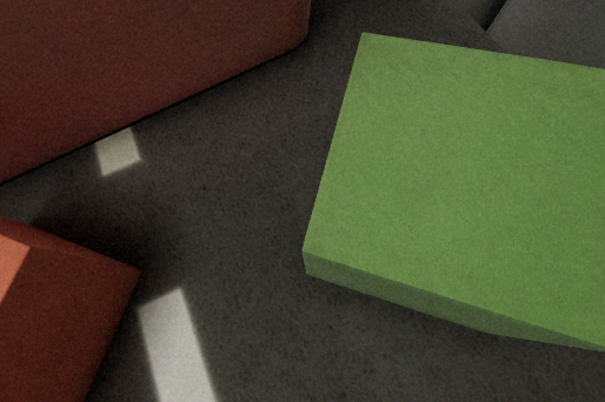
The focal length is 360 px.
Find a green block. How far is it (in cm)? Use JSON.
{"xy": [512, 210], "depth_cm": 7.3}
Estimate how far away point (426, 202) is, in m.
0.076
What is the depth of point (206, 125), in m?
0.162
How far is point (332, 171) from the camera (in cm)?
8.2
